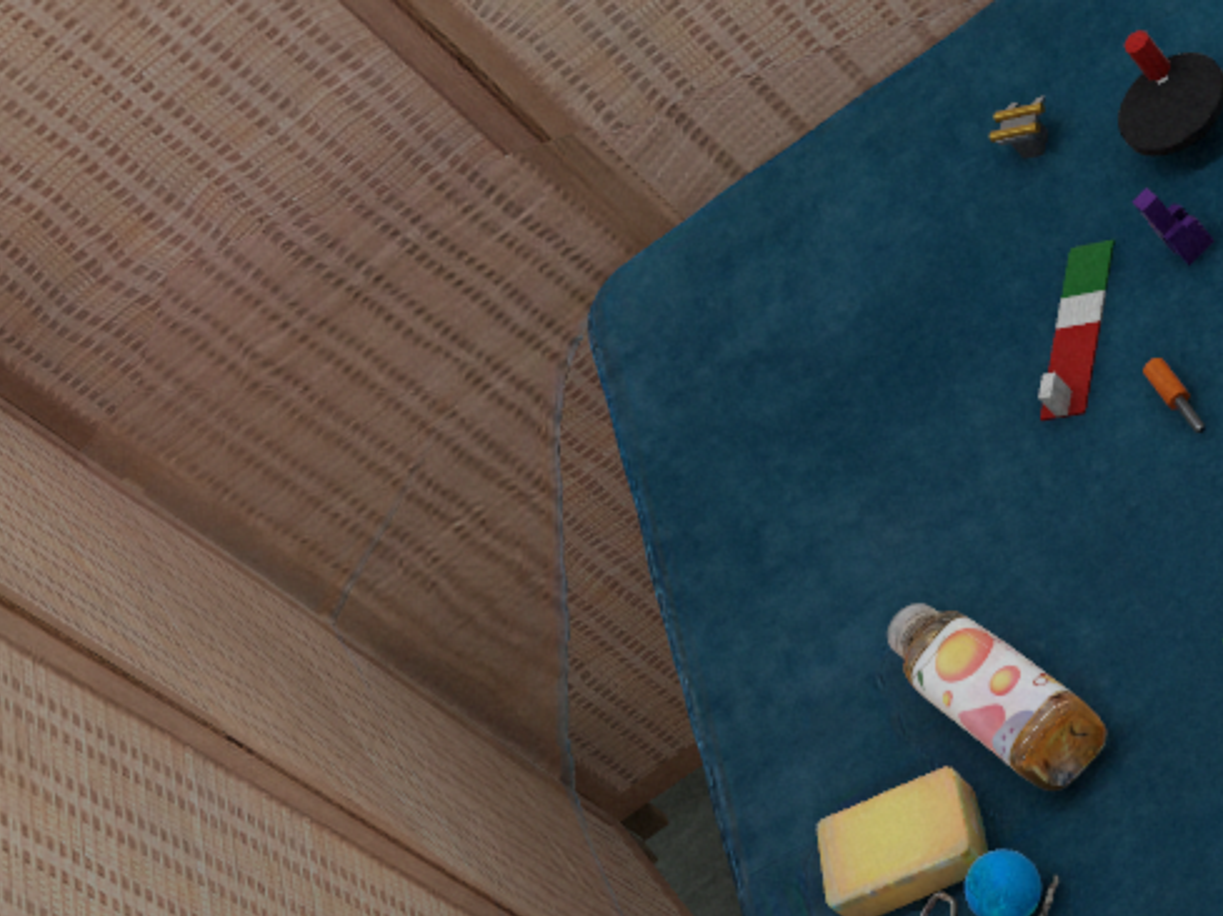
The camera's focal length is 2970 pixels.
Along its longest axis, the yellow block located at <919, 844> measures 0.12 meters.
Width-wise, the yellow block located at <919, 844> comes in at 0.08 meters.
